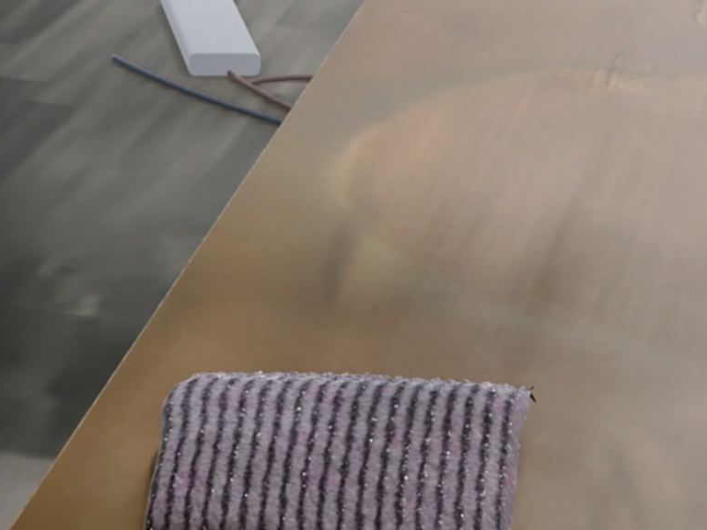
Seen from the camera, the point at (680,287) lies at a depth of 836 millimeters.
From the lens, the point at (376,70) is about 1016 millimeters away.
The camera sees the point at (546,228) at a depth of 875 millimeters.
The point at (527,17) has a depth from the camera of 1092 millimeters.
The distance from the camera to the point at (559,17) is 1096 millimeters.
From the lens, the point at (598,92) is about 1009 millimeters away.
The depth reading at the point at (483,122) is 968 millimeters.
